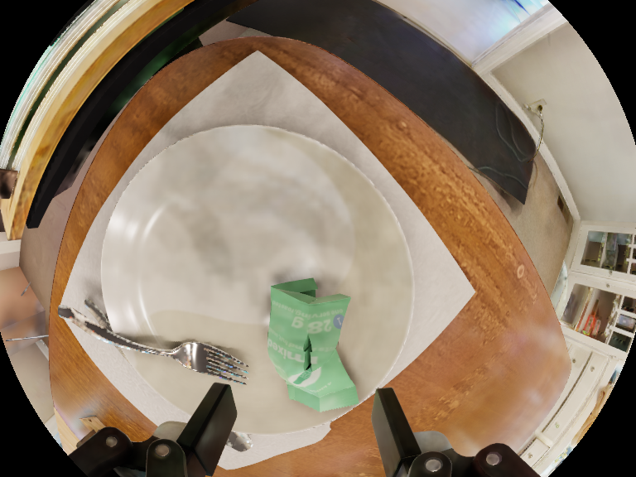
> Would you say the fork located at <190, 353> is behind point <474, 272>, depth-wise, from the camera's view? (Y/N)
N.
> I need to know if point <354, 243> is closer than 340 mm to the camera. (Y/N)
Y.
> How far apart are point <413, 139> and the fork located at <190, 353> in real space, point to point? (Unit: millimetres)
237 mm.
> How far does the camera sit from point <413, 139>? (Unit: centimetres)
15.8 cm.
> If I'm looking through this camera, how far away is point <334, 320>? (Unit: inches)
4.7 in.
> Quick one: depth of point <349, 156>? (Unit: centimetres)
15.2 cm.
